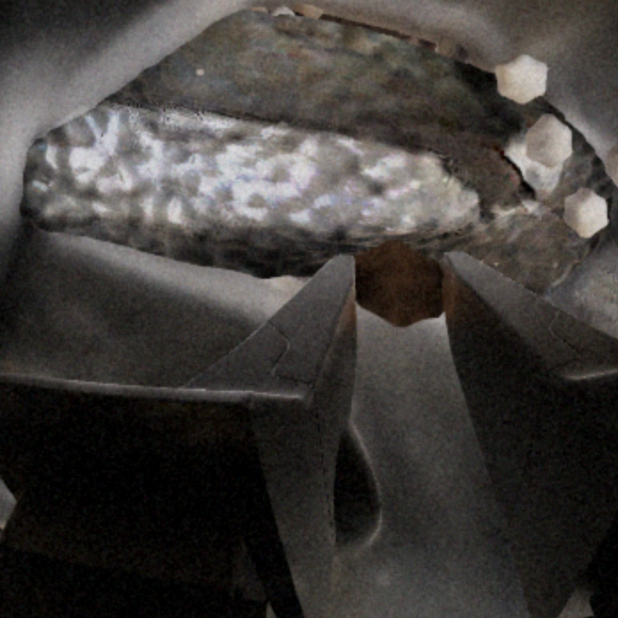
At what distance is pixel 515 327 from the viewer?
7.0cm

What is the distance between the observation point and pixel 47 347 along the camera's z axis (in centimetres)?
12.5

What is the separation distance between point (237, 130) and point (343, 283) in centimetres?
5.8

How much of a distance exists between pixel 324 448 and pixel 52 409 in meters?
0.039

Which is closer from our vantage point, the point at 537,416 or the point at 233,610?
the point at 233,610

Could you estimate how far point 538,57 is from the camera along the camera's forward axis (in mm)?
102

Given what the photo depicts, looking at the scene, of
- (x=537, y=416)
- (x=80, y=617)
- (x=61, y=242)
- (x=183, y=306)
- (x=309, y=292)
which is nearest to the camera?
(x=80, y=617)

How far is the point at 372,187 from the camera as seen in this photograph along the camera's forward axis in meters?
0.121

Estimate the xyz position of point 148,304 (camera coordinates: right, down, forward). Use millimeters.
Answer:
(-36, 0, 114)

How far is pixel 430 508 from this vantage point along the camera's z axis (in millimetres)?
104

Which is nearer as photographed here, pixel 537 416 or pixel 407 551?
pixel 537 416

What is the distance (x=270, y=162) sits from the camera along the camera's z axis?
126 millimetres

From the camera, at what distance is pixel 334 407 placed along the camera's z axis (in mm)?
77

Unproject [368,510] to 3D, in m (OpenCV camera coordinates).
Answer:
(0.008, 0.032, 0.079)

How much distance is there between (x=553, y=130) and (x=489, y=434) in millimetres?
73

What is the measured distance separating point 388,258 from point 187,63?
79mm

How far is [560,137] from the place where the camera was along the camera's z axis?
0.358 feet
